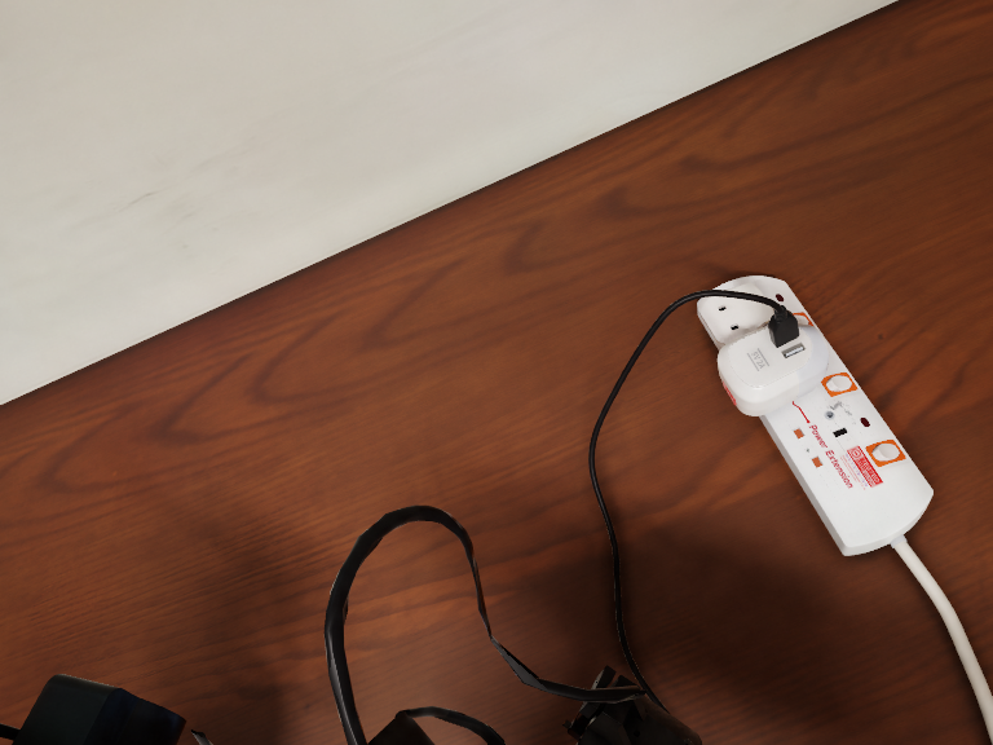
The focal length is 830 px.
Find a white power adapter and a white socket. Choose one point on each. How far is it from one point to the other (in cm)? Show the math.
White power adapter: at (746, 378), depth ≈ 52.8 cm
White socket: at (842, 477), depth ≈ 51.6 cm
Difference across the image ≈ 8.3 cm
Depth difference = 52.8 - 51.6 = 1.2 cm
Total distance = √(difference across the image² + depth difference²) = √(8.3² + 1.2²) = 8.4 cm
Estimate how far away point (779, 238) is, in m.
0.639
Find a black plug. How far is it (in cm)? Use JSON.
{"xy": [788, 330], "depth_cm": 51.7}
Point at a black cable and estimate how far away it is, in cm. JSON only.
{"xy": [601, 415], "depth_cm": 54.0}
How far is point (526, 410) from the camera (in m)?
0.628
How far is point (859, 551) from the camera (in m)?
0.506
